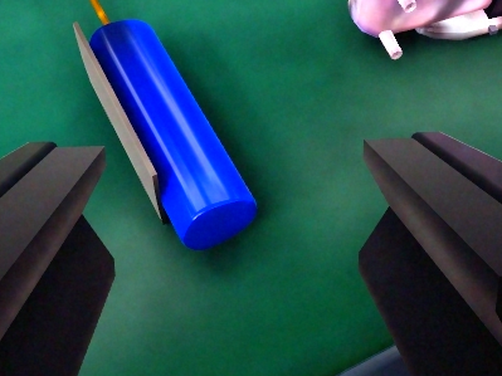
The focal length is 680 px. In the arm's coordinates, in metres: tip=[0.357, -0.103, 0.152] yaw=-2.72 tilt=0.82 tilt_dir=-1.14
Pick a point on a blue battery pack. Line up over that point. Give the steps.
Blue battery pack: pixel (116, 54)
Where the gripper would land: (238, 329)
Offset right in the image ~ -0.029 m
Offset up in the image ~ 0.067 m
Image right, in the arm's axes = (cos(yaw), sin(yaw)) = (cos(-2.72), sin(-2.72)) = (-0.912, -0.409)
Image up, in the arm's axes = (-sin(yaw), cos(yaw)) = (0.409, -0.912)
Move = offset right * image right + offset up * image up = -0.029 * (-0.912, -0.409) + 0.067 * (0.409, -0.912) = (0.054, -0.049) m
Target = tip + move = (0.357, -0.103) + (0.054, -0.049) = (0.411, -0.152) m
Distance to move = sqrt(0.054**2 + (-0.049)**2) = 0.073 m
Lined up before moving (within 0.02 m)? 0.073 >= 0.02, so no
